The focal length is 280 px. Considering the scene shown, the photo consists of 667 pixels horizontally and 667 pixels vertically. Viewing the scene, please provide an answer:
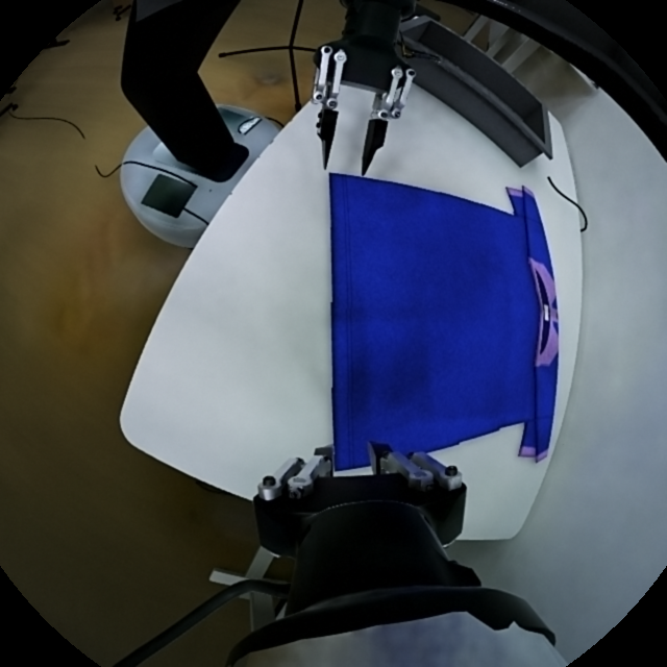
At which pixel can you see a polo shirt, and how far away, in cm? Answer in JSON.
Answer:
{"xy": [427, 318], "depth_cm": 29.2}

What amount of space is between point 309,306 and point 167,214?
697 mm

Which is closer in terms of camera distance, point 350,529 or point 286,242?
point 350,529

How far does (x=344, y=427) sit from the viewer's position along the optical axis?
0.258 meters

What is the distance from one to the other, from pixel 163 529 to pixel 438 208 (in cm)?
133.3

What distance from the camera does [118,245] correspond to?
2.762ft

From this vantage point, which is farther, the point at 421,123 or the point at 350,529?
the point at 421,123

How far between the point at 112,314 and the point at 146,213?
0.430m

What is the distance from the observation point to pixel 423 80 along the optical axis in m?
0.333

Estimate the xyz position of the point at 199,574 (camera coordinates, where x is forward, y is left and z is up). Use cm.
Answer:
(78.6, 57.5, -103.6)

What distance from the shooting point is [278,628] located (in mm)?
26

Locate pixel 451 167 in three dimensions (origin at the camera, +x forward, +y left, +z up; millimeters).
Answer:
(337, -174, 245)

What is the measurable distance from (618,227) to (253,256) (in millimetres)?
702

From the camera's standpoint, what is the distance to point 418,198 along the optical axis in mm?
306

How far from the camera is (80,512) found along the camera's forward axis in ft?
2.213

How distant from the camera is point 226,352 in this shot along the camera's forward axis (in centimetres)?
24.2

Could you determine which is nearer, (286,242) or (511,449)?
(286,242)

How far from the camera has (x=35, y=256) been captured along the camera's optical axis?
0.713 m
